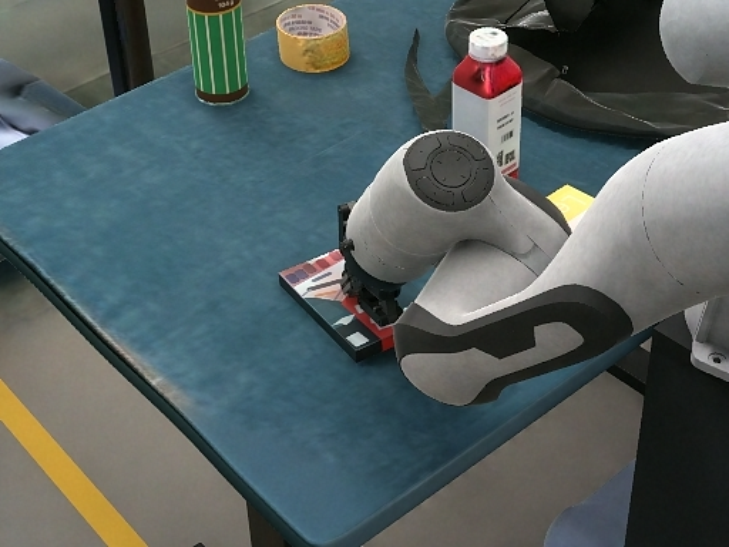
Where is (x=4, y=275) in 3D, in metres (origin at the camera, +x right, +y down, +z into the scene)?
(-0.693, 0.004, 2.712)

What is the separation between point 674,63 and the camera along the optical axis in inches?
45.09

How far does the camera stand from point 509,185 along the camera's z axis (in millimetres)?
1110

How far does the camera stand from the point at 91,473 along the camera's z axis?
7.558 feet

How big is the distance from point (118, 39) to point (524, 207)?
53.89 inches

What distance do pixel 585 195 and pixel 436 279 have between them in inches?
18.37

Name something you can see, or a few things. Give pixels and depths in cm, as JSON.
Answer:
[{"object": "green cylindrical can", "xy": [214, 42], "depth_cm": 165.5}, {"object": "yellow tape roll", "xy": [299, 29], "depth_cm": 181.4}]

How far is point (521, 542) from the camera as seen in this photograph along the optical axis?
7.113 ft

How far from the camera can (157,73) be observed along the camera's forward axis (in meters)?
3.282

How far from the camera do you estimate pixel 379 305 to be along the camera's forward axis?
51.94 inches

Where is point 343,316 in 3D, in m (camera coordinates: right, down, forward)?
(-0.020, 0.042, 1.377)

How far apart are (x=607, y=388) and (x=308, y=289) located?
3.725 feet

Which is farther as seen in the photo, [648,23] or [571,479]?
[571,479]

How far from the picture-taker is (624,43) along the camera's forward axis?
1.792 metres

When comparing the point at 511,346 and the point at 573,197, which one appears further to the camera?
the point at 573,197

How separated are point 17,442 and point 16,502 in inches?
5.33

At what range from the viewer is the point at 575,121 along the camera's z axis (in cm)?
162.5
